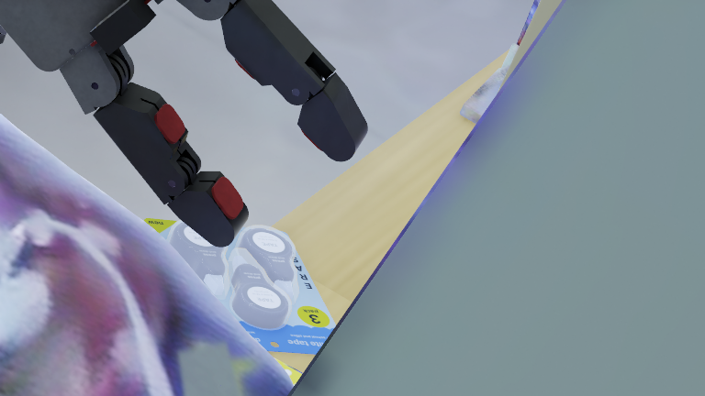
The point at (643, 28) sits 76.8 centimeters from the camera.
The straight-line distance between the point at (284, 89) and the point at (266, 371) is 66.2 centimeters.
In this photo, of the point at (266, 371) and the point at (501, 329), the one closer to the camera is the point at (501, 329).
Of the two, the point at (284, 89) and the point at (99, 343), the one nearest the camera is the point at (99, 343).
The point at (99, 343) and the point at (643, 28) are 46.2 centimeters apart.
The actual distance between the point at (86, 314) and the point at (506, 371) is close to 47.4 centimeters.
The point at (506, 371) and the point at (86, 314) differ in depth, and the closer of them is the point at (506, 371).
